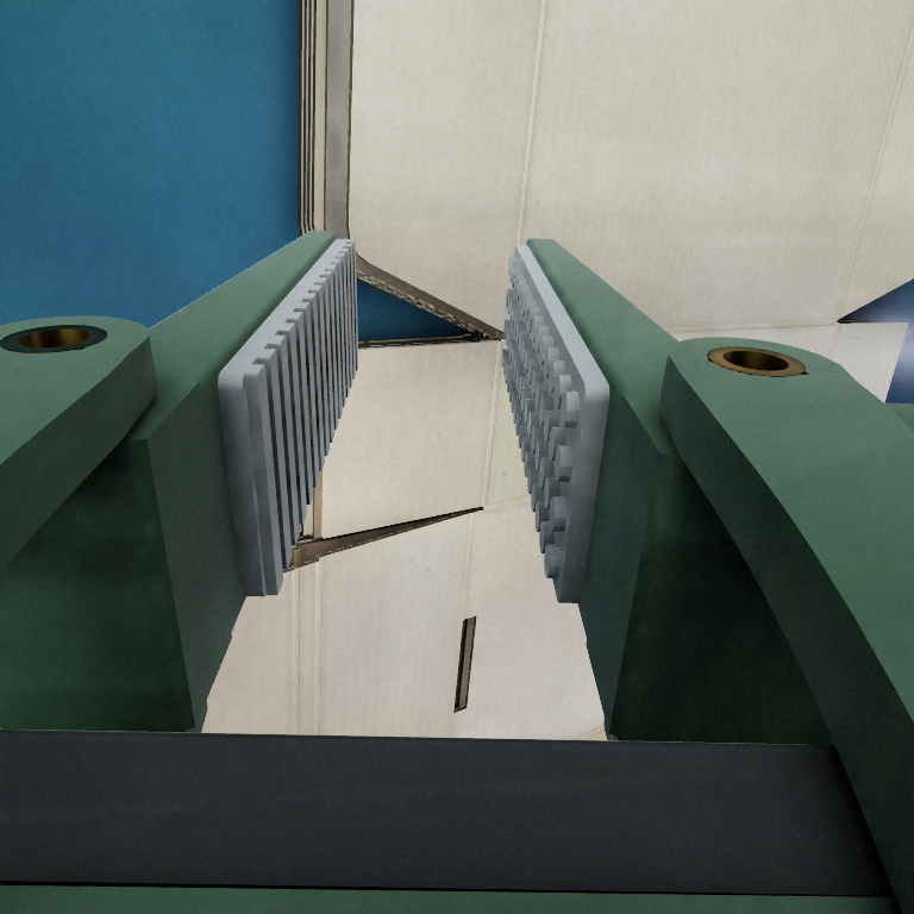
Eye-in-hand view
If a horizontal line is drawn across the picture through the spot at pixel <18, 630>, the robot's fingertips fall above it.
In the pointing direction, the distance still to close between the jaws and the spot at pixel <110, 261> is 0.036 m.
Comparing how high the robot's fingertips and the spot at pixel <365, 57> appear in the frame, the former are lower.
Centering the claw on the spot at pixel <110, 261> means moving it 0.069 m left and 0.001 m up.
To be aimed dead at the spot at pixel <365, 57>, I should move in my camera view up.
